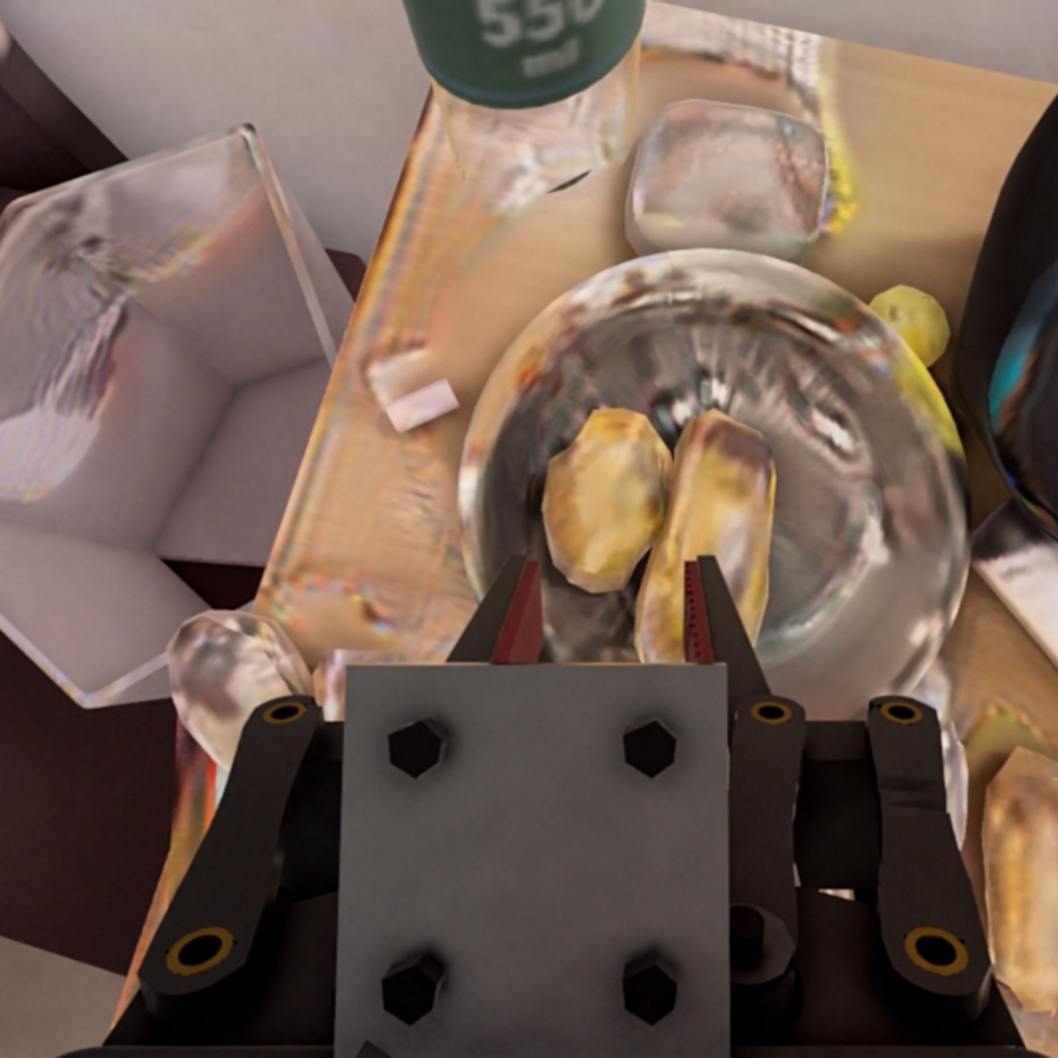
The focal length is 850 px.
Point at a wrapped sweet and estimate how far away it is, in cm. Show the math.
Location: (1021, 856)
Edge pixels: (1030, 751), (1044, 1018)
Size in the image = sqrt((1044 - 1030)^2 + (1018 - 751)^2) = 267 px
Physical size ≈ 7.1 cm
Distance = focal length * physical size / size in the image = 850 * 7.1 / 267 = 22.6 cm
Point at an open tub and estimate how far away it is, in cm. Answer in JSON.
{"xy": [184, 366], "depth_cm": 44.6}
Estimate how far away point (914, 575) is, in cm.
25.2
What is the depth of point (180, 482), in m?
0.479
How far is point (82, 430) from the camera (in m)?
0.401
